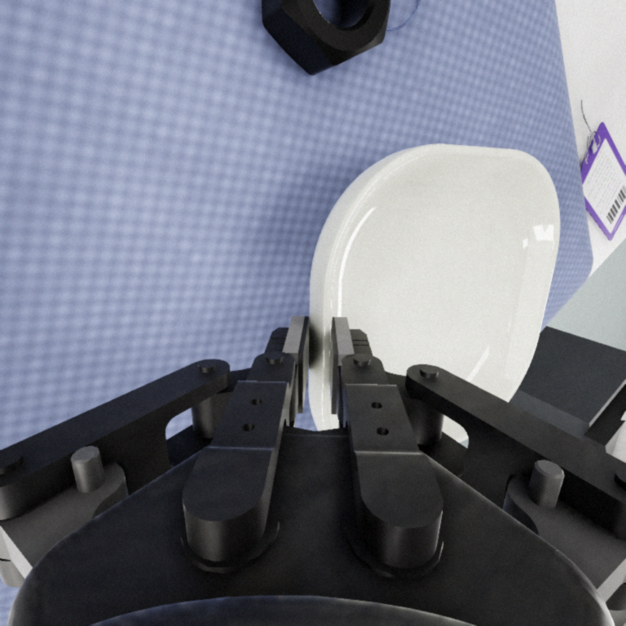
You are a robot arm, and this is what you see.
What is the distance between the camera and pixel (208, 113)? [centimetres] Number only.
15

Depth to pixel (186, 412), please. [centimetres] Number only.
18

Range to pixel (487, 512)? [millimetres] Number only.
65

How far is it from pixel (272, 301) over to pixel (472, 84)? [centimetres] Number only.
16

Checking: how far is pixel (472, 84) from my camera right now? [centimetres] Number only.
21

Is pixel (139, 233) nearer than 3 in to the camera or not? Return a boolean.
false

